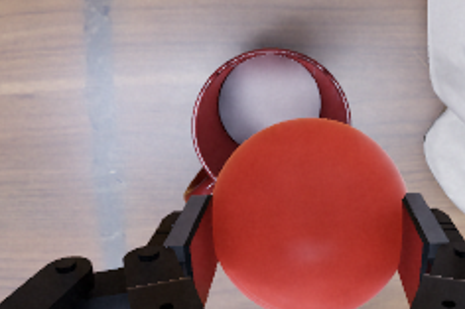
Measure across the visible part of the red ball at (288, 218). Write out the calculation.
True size ≈ 5.2 cm
Endpoints: (212, 218), (401, 218)
Size in the image = 401 - 212 = 189 px
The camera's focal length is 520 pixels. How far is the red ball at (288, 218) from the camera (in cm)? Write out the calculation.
Distance = focal length * true size / size in the image = 520 * 5.2 / 189 = 14.3 cm
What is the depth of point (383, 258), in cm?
13.9
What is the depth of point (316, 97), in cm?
34.2
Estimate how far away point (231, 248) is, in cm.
14.0
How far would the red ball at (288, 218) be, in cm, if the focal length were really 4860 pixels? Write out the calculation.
Distance = focal length * true size / size in the image = 4860 * 5.2 / 189 = 133.7 cm
